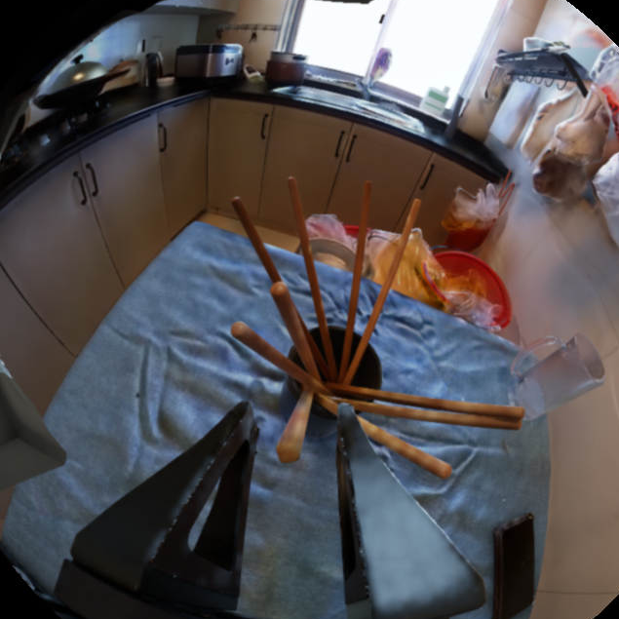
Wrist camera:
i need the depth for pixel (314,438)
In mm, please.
267 mm
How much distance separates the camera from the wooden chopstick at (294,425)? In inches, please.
3.7 in
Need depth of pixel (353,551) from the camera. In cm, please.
6.2 cm
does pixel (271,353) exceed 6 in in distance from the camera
No
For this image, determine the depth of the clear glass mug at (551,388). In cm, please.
26.6 cm
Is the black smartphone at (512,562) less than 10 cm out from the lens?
No
